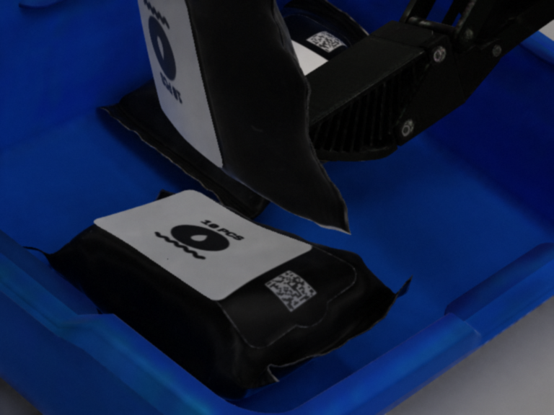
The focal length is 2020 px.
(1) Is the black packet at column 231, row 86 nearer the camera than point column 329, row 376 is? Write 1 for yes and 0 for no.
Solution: 1
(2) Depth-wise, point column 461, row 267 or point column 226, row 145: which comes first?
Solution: Point column 226, row 145.
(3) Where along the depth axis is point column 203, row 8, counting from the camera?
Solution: ~53.1 centimeters.
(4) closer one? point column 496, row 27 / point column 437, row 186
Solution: Point column 496, row 27.
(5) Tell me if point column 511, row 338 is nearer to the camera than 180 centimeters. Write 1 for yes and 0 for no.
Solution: 1
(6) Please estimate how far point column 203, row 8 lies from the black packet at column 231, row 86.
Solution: ~2.3 centimeters.
